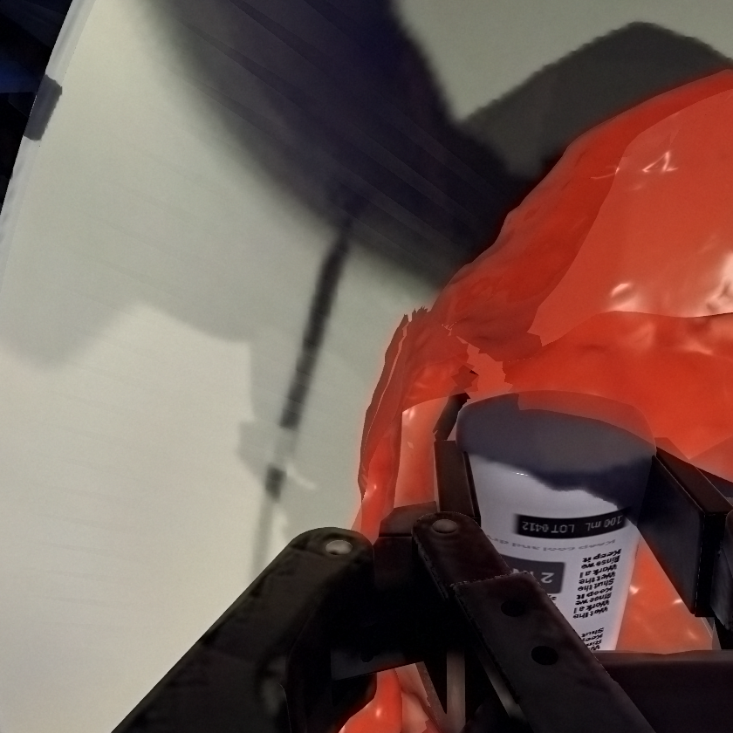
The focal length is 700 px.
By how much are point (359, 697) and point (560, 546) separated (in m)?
0.07

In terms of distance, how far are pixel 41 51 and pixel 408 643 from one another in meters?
0.20

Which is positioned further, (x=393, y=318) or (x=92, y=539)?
(x=92, y=539)

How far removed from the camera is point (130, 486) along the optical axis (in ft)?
0.74

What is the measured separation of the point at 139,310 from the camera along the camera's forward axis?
200 mm

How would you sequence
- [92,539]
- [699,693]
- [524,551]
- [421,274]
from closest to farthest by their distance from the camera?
[699,693] < [524,551] < [421,274] < [92,539]

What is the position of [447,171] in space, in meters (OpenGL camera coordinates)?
(0.021, 0.051, -0.180)

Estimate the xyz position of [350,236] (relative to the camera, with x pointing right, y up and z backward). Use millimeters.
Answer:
(-4, 35, -188)

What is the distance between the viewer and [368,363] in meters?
0.20

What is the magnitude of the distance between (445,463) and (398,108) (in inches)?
3.51

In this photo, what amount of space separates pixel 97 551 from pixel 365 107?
0.539 feet

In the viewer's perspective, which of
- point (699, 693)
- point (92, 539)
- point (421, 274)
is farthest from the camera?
point (92, 539)

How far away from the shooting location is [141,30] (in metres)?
0.17

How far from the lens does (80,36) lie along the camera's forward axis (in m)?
0.17

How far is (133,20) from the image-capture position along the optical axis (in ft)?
0.55

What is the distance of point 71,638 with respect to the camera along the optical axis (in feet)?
0.83

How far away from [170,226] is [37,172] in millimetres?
36

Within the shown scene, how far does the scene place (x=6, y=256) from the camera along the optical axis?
7.68 inches

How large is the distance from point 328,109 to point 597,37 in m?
0.07

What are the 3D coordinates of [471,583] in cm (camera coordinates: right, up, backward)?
(1.5, -3.0, -9.8)

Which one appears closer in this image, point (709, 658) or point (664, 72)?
point (709, 658)

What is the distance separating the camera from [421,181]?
18.1 centimetres

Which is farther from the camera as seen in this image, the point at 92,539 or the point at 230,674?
the point at 92,539
